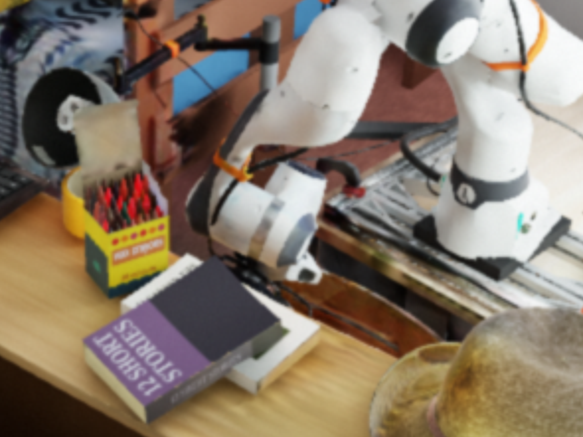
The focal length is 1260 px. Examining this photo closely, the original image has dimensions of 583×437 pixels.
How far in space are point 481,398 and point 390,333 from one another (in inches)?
33.44

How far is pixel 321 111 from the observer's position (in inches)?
63.40

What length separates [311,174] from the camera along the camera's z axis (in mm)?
1834

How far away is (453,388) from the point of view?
1.12 metres

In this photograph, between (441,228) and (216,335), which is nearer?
(216,335)

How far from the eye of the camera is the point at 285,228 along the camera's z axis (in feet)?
5.78

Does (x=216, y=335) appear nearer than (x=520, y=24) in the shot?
Yes

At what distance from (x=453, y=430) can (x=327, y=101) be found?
0.60m

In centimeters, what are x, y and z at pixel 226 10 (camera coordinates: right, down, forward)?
(-15.5, -49.5, 299.3)

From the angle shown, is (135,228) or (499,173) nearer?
(135,228)

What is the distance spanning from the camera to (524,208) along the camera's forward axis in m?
2.01

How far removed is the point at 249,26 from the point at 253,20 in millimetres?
19

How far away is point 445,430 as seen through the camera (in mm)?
1117

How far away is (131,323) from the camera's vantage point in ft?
4.01

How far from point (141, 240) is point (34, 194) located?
224 millimetres

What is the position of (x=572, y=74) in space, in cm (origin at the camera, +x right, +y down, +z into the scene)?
(39.3, -20.3, 181.0)

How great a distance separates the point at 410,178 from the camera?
88.89 inches
